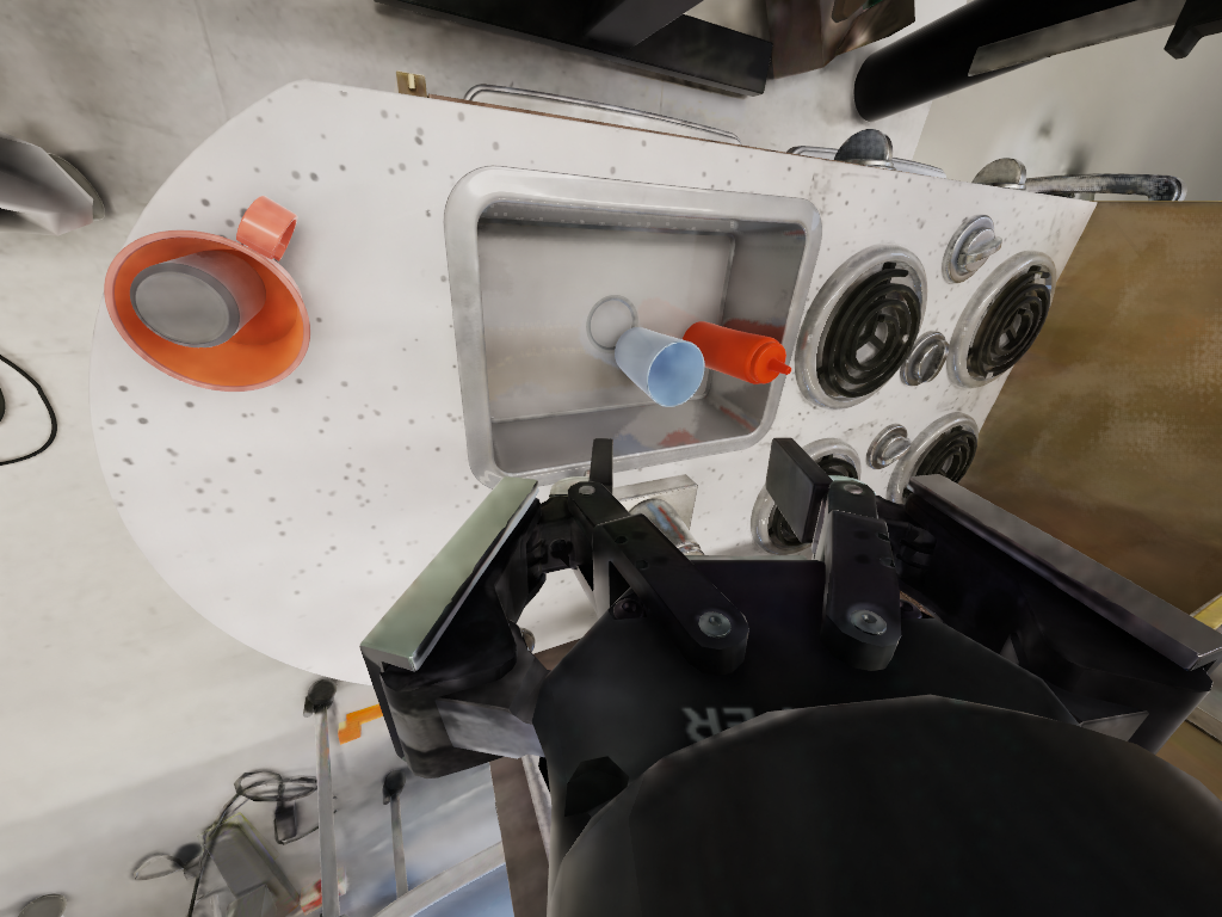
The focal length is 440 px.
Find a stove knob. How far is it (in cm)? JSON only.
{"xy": [976, 252], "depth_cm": 36.1}
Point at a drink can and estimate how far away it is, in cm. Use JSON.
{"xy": [208, 293], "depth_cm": 14.8}
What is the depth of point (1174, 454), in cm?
40.5
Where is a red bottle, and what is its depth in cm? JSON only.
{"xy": [733, 361], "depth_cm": 32.5}
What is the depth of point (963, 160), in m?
1.060
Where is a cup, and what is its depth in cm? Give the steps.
Location: (661, 358)
Edges: (627, 330), (695, 392)
Apparent span = sqrt((695 - 627)^2 + (392 - 330)^2) = 92 px
Actual span: about 7.5 cm
Distance from the camera = focal length * actual span / apparent span = 440 * 7.5 / 92 = 35.9 cm
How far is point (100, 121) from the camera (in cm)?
50.4
